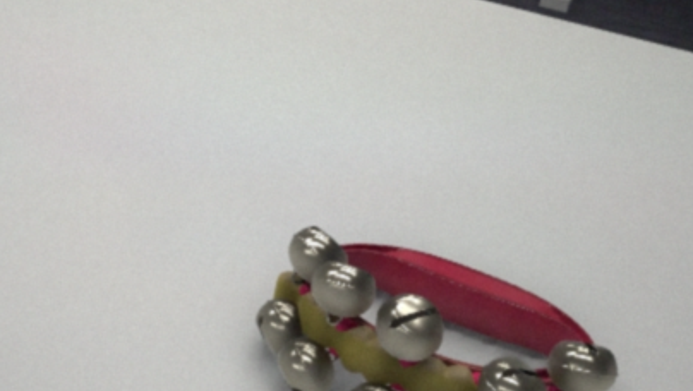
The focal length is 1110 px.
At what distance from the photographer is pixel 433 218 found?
1.425ft

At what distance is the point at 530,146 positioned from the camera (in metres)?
0.499

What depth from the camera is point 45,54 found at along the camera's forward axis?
1.663ft

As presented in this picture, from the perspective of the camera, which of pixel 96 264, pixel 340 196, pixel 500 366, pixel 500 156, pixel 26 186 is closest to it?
pixel 500 366

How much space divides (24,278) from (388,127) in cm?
19.0

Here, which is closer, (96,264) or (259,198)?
(96,264)

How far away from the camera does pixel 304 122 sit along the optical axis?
1.596 ft

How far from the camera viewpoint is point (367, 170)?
45.9cm

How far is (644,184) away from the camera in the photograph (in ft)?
1.587

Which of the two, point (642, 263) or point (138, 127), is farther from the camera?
point (138, 127)

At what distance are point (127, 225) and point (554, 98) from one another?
9.46 inches

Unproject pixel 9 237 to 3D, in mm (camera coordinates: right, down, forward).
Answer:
(-118, 15, 381)

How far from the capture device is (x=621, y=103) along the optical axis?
0.552m

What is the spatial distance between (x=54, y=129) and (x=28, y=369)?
0.486ft

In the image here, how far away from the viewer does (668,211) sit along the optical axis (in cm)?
46.6

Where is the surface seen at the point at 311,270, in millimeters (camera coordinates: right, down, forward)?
(-11, 23, 335)
